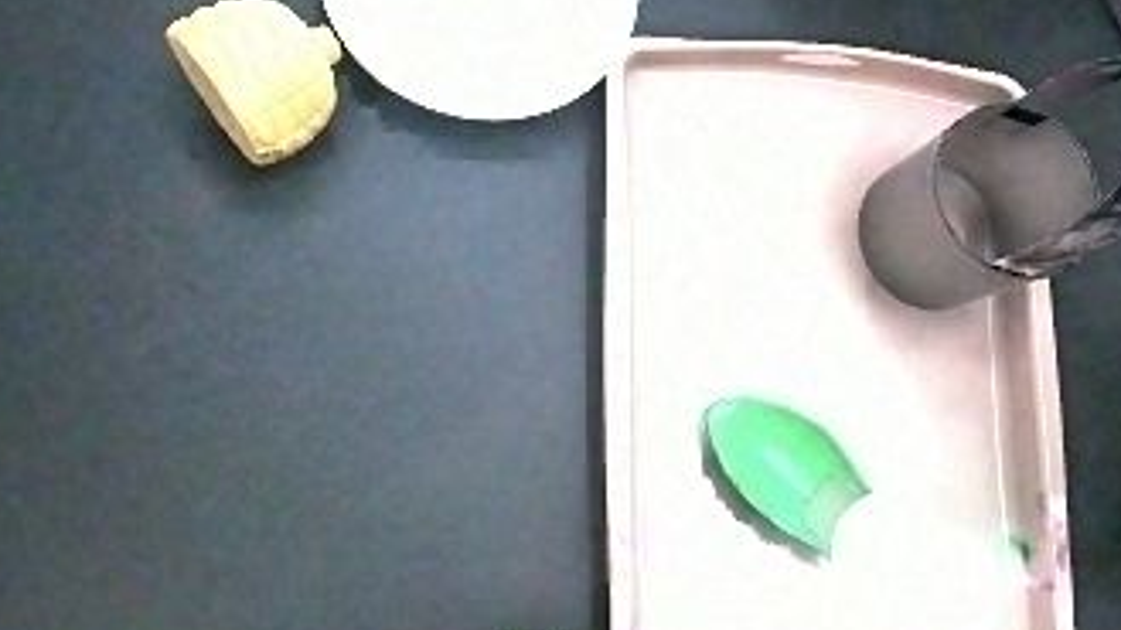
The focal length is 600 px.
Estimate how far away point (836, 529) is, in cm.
19.3
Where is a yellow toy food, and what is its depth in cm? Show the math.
Location: (277, 73)
Edge pixels: (207, 105), (320, 27)
Size in pixels = sqrt((320 - 207)^2 + (105 - 27)^2) = 137 px
Physical size ≈ 3.8 cm
Depth = focal length * physical size / size in pixels = 600 * 3.8 / 137 = 16.6 cm
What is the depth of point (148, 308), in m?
0.172
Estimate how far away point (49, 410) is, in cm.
16.6
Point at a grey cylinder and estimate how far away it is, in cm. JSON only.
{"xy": [1040, 171], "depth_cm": 19.1}
